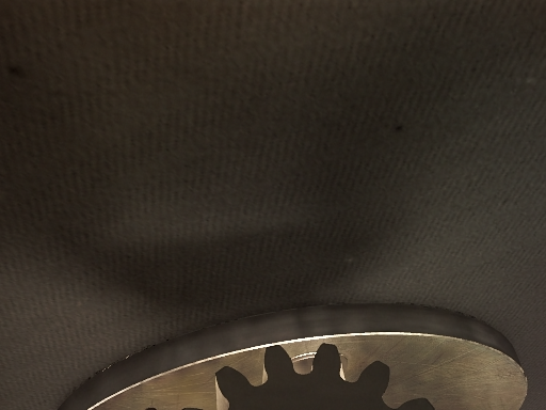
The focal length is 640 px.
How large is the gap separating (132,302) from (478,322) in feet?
0.27

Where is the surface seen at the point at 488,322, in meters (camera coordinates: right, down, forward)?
(0.054, 0.029, 0.159)

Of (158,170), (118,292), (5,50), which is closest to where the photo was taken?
(5,50)

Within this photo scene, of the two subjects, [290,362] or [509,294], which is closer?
[290,362]

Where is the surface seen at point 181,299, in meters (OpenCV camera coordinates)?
(-0.018, 0.019, 0.129)

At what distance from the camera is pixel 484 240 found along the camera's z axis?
0.13 m

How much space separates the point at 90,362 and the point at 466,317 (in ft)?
0.29

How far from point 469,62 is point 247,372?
8.3 cm

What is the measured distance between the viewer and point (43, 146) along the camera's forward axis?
91 mm

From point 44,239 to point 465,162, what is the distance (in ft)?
0.24

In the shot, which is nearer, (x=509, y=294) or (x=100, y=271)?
(x=100, y=271)

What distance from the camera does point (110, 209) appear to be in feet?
0.34

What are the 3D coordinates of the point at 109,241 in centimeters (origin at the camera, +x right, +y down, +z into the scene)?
(-2.8, 0.6, 11.1)

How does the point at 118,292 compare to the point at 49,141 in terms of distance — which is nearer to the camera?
the point at 49,141

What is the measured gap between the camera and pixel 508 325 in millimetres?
162

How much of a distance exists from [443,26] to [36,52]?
5.3cm

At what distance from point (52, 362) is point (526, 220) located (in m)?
0.10

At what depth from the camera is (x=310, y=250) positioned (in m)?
0.12

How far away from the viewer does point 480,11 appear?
84 millimetres

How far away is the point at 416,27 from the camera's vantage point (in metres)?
0.09

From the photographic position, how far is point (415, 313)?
14.3cm

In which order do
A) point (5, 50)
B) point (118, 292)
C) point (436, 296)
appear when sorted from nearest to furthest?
point (5, 50) → point (118, 292) → point (436, 296)

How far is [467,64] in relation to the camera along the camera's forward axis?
0.300ft
